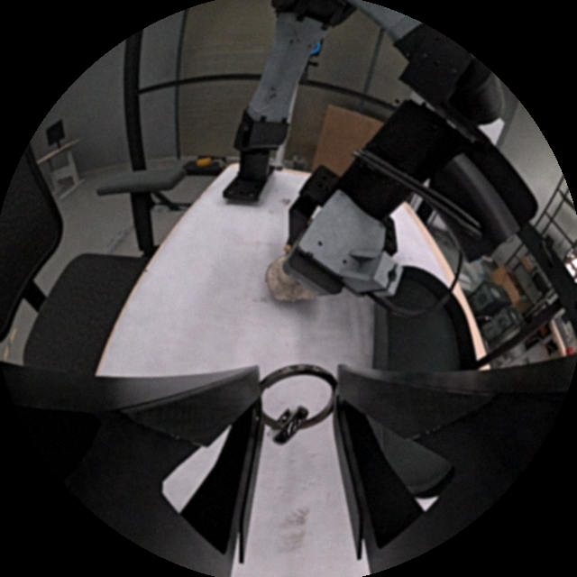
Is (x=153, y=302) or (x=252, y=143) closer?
(x=153, y=302)

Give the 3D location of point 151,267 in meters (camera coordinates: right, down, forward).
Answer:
(-0.181, -0.028, 0.228)

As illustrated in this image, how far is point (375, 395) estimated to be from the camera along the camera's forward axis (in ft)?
0.107

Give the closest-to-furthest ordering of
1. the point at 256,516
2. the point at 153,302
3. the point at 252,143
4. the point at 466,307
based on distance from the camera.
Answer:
1. the point at 256,516
2. the point at 153,302
3. the point at 252,143
4. the point at 466,307

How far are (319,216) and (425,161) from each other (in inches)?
3.57

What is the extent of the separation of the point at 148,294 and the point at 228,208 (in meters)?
0.205

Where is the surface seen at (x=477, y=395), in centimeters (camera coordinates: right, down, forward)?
(1.8, 1.0, 1.1)

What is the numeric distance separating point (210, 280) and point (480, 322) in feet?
5.686

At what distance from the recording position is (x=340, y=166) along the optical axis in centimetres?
159.9

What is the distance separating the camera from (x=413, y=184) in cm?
8.6

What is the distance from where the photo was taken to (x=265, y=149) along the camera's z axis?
1.088 ft

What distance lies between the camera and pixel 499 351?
13.0 cm

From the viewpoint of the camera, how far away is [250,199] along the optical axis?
33.0 centimetres

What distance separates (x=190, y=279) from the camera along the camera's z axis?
227 millimetres

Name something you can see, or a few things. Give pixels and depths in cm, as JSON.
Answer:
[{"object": "silver metal key ring", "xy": [306, 370], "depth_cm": 5.6}]

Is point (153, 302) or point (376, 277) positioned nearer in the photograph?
point (376, 277)

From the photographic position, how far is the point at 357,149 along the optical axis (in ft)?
4.701

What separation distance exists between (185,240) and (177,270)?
2.41 inches
